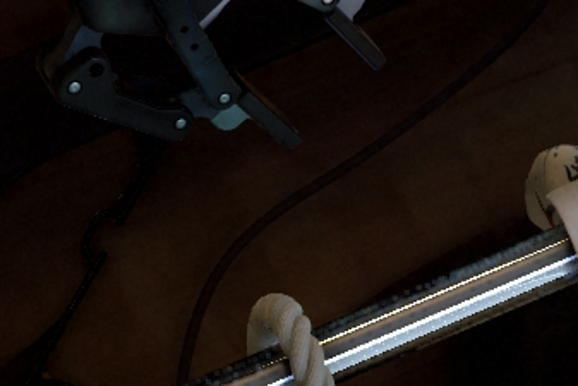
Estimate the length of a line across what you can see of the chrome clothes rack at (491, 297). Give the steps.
True size ≈ 2.1 cm
Edges: (436, 276), (459, 330)
Size in the image = √((459 − 436)² + (330 − 276)²) = 59 px
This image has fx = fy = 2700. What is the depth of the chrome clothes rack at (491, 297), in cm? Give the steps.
Depth = focal length × true size / size in the image = 2700 × 2.1 / 59 = 96.1 cm
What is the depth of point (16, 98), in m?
1.822
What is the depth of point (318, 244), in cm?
188.8
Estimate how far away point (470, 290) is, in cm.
95.5
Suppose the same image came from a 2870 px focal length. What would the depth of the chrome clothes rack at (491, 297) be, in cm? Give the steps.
Depth = focal length × true size / size in the image = 2870 × 2.1 / 59 = 102.2 cm
